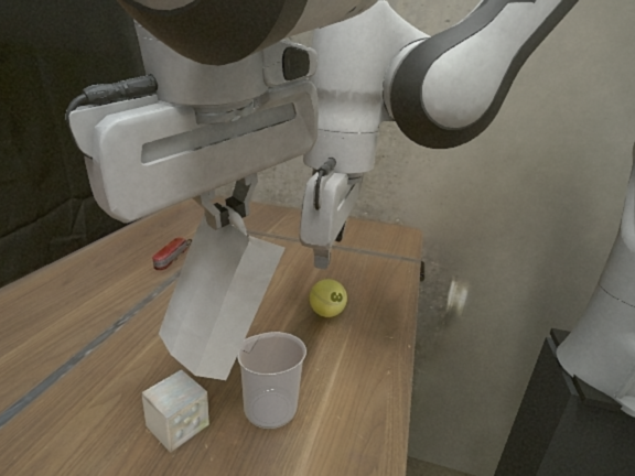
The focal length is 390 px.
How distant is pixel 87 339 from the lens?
1.979ft

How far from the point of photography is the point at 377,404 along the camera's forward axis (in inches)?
20.80

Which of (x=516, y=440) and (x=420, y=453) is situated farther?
(x=420, y=453)

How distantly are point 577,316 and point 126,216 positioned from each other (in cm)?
121.7

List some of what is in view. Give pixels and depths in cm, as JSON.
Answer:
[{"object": "white cube", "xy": [167, 414], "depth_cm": 42.5}, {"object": "clear cup", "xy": [269, 364], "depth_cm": 51.8}, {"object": "white folded sheet", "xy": [200, 328], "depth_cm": 37.7}, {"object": "yellow tennis ball", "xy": [323, 303], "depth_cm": 66.8}, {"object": "red pocket knife", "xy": [168, 251], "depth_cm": 83.0}]

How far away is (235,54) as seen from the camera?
0.511ft

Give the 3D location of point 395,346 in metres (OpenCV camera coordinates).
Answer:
(0.127, 0.177, 0.643)

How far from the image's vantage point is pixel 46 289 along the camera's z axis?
2.361 ft

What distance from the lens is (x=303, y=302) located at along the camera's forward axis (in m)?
0.74

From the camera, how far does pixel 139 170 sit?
0.886 feet

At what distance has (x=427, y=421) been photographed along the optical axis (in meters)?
1.36

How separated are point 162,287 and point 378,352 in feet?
1.39

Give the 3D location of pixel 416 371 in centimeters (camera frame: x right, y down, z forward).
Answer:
(32.6, 44.3, 130.5)

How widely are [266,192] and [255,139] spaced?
90.0 centimetres

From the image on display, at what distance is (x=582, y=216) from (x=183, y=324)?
3.396 feet

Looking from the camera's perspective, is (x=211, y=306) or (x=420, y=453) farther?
(x=420, y=453)

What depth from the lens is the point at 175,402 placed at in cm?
44.0

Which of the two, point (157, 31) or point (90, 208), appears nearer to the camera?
point (157, 31)
